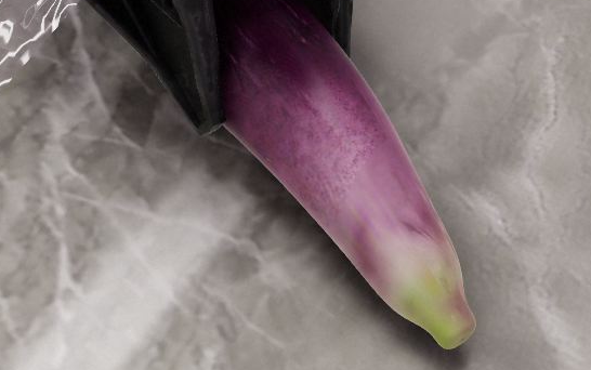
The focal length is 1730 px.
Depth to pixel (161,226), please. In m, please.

About 0.529 m.

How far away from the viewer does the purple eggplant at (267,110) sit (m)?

About 0.503 m.

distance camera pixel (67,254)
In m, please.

About 0.524 m.

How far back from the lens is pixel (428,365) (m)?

About 0.500 m.

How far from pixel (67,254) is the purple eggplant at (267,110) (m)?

About 0.078 m.

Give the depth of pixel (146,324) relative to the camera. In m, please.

About 0.510 m.

